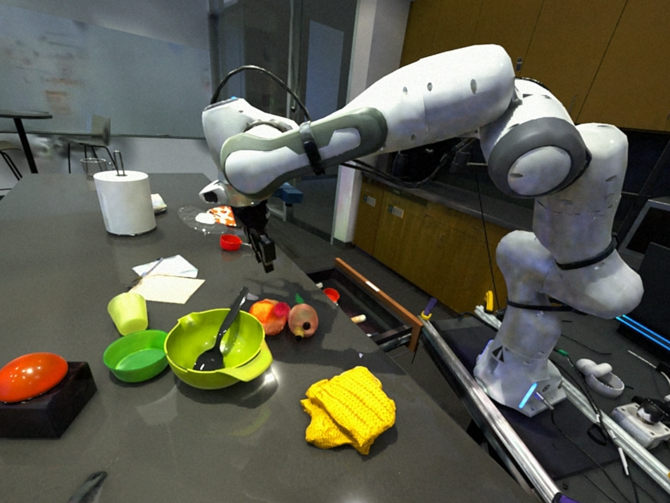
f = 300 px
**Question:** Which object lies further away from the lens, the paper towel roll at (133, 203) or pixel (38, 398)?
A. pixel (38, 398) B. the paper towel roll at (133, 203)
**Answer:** B.

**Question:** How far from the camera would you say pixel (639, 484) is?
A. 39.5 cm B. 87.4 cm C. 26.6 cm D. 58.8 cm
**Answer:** D.

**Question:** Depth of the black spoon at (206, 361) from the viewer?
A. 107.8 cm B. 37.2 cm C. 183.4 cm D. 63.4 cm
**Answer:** D.

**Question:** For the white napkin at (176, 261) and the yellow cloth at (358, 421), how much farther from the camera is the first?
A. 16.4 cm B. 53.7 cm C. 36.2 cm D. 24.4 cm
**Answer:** B.

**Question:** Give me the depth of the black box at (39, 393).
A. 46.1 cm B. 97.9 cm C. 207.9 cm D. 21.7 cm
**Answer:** A.

